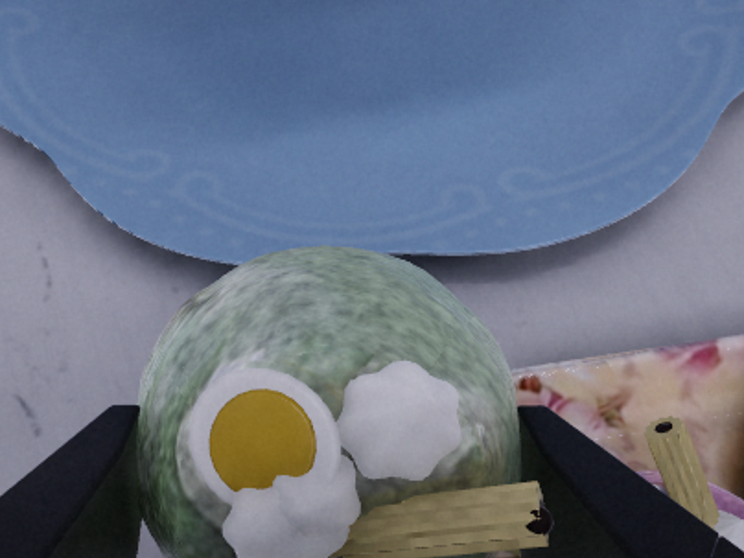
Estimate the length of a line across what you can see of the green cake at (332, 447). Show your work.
Real span ≈ 4.8 cm
Edge pixels: (138, 503), (515, 396)
Span in the image = √((515 - 138)² + (503 - 396)²) = 392 px
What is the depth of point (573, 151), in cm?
22.9
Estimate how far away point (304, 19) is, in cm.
26.4
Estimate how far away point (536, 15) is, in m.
0.26
